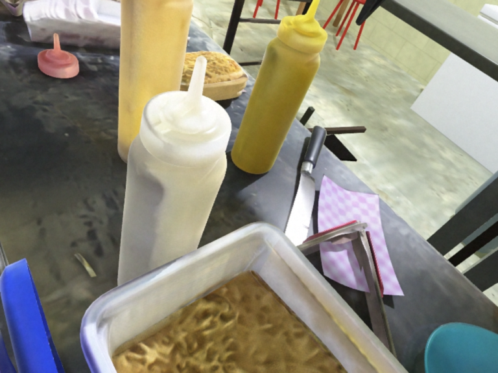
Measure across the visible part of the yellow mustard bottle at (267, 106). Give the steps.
Physical size ≈ 6.2 cm
Edges: (249, 99), (294, 117)
Apparent size = √((294 - 249)² + (117 - 99)²) = 48 px
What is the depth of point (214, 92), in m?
0.547
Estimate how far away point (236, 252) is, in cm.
30.1
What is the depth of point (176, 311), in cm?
29.2
